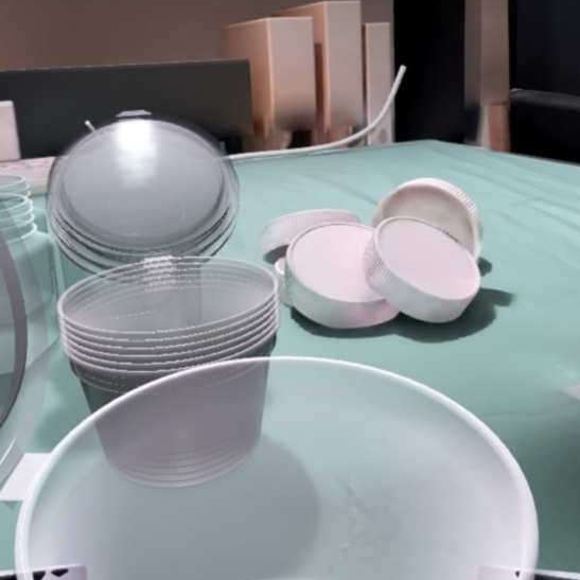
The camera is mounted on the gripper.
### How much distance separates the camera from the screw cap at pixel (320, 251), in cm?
33.4 cm

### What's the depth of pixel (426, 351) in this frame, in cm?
29.2 cm

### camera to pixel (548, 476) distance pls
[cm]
20.9 cm

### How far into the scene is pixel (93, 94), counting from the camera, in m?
0.778 m

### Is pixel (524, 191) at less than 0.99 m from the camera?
yes

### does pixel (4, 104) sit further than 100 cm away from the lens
no

